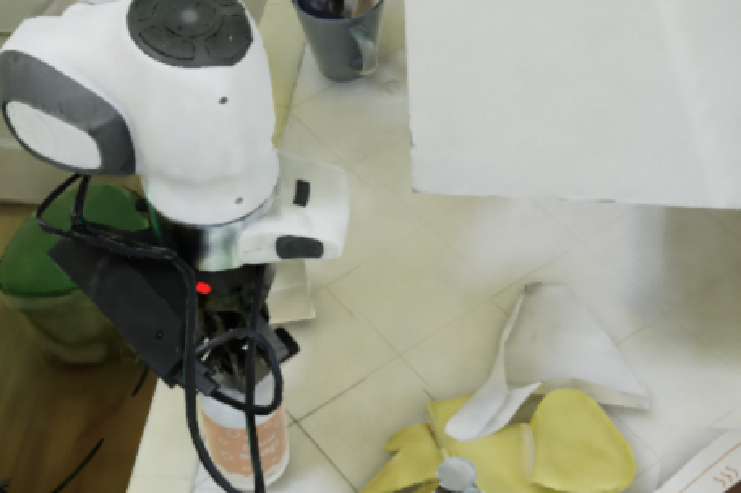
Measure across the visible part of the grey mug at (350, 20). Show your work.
True size ~ 8.2 cm
Edges: (301, 25), (382, 18)
Apparent size = sqrt((382 - 301)**2 + (25 - 18)**2) = 81 px
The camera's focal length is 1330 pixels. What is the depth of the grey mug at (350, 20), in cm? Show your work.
Distance = focal length * true size / apparent size = 1330 * 8.2 / 81 = 134.6 cm
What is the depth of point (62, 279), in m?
2.220
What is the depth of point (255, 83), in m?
0.753
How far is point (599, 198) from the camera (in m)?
0.820
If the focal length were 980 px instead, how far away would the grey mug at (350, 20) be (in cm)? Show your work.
Distance = focal length * true size / apparent size = 980 * 8.2 / 81 = 99.2 cm
